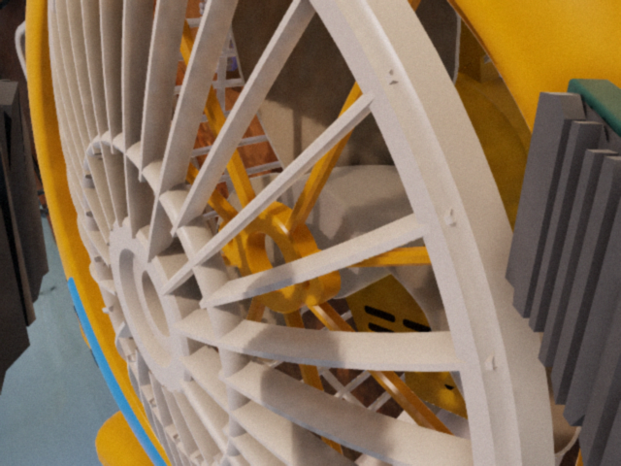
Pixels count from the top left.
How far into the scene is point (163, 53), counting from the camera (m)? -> 0.124
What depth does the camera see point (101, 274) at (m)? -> 0.192
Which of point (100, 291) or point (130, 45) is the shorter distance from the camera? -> point (130, 45)
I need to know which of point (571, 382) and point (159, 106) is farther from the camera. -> point (159, 106)
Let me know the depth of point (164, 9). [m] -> 0.120
